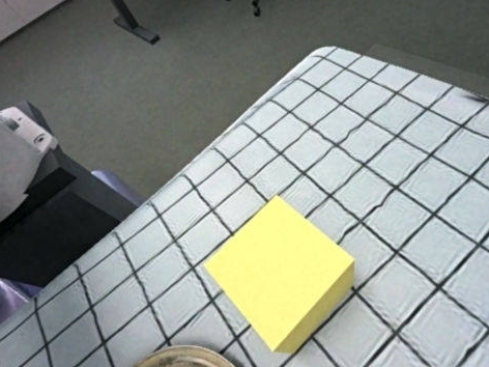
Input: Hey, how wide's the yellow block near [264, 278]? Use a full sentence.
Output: The real-world width of the yellow block near [264, 278] is close to 3.4 inches.
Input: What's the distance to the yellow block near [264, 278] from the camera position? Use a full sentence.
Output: The yellow block near [264, 278] sits 7.1 inches from the camera.
